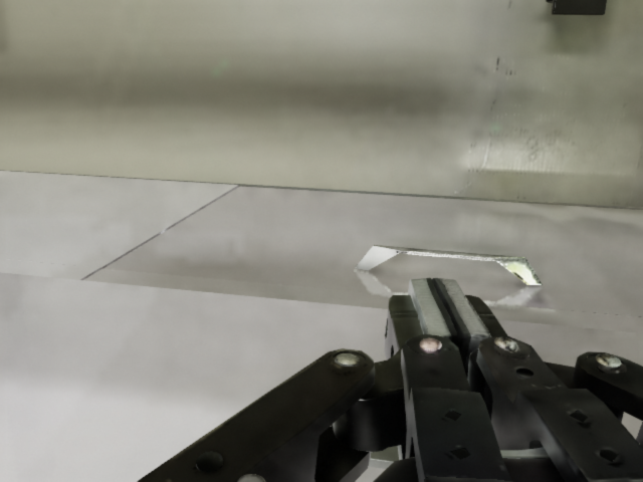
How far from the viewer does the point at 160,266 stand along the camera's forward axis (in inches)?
22.14

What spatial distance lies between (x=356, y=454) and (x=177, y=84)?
95.7 centimetres

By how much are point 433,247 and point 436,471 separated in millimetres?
573

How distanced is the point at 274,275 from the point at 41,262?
23.7cm

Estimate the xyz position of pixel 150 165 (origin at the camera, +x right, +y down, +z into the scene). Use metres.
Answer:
(-0.315, -0.140, 1.038)

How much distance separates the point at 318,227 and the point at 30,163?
68.1cm

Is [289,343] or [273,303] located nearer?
[289,343]

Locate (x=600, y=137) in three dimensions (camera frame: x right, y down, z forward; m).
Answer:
(0.436, -0.163, 0.881)

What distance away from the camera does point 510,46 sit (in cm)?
86.7

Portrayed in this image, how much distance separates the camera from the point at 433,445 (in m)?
0.085

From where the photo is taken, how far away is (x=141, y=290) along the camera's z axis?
331 mm

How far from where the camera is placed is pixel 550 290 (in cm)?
52.2

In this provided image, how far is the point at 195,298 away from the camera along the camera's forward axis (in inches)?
12.65

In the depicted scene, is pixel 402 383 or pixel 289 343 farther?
pixel 289 343

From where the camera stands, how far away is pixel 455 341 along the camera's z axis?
0.129m

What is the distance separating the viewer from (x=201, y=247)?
62.4 centimetres

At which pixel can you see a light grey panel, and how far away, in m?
(35, 225), 0.691 m

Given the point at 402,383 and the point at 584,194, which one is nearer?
the point at 402,383
